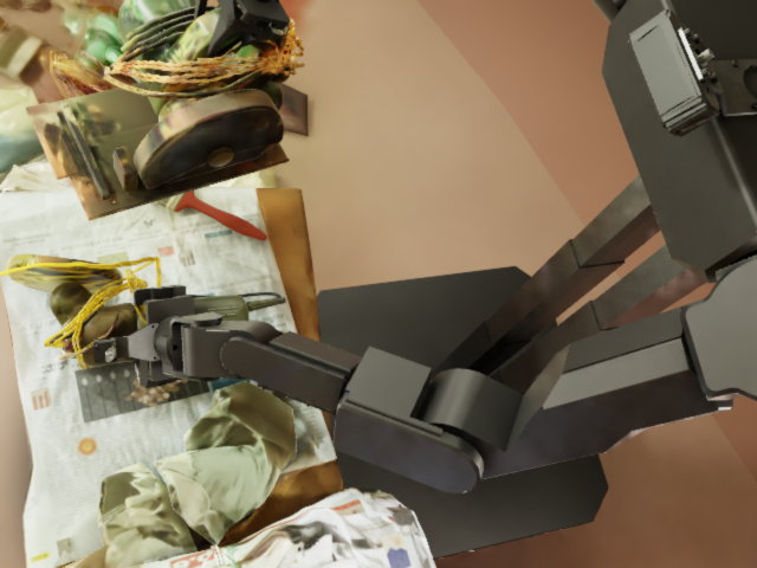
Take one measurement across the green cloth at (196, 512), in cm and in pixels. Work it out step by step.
Actual span ≈ 13.2 cm
Endpoints: (156, 460), (219, 541)
Span in the image = √((219 − 156)² + (541 − 460)²) = 103 px
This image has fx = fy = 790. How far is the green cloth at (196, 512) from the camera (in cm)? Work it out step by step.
Distance from the camera = focal length × actual span / span in the image = 790 × 13.2 / 103 = 101.2 cm
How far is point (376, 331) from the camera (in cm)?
176.3
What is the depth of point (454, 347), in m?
1.791
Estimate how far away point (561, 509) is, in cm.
170.1
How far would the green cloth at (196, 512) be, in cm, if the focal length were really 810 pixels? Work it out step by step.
Distance from the camera = focal length × actual span / span in the image = 810 × 13.2 / 103 = 103.8 cm
